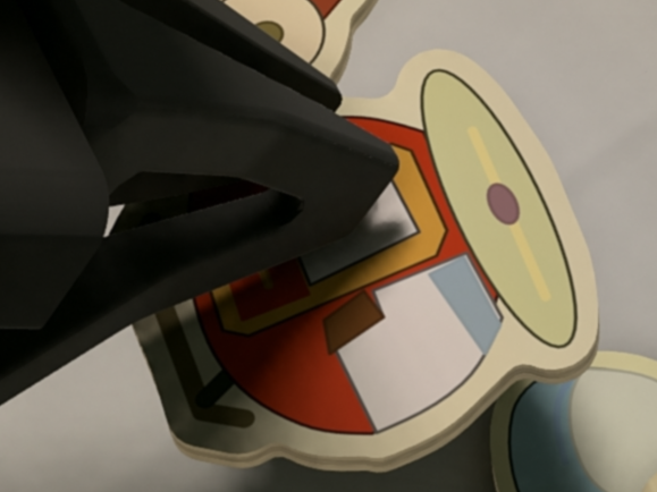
### Do you think the spot at pixel 506,374 or the spot at pixel 616,285 is closer to the camera?
spot at pixel 506,374

### How far does the camera sit from the spot at pixel 22,376? I need it in mm. Digits only.
422

### Checking: how far is the spot at pixel 266,277 from my camera right now? I need it in mm. Digits only.
454

### Tell me how far into the scene the spot at pixel 136,294 sits, measured from the camera. I need it in mm. Digits only.
429

